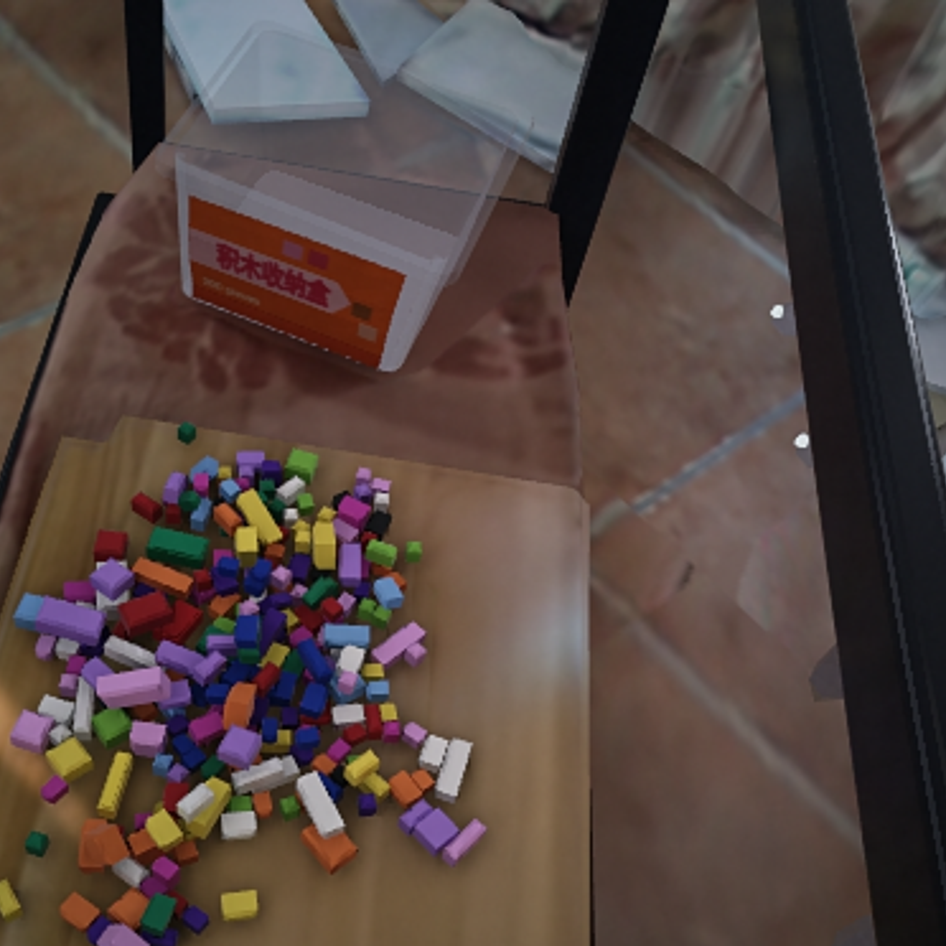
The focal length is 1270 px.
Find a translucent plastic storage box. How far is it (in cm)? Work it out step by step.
Location: (303, 232)
Edges: (170, 131), (473, 246)
Size in pixels = sqrt((473 - 170)**2 + (246 - 131)**2) = 324 px
True size ~ 20.1 cm
Distance = focal length * true size / size in pixels = 1270 * 20.1 / 324 = 78.8 cm
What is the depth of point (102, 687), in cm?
63.3
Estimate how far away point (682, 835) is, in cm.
121.6
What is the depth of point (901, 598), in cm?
27.6
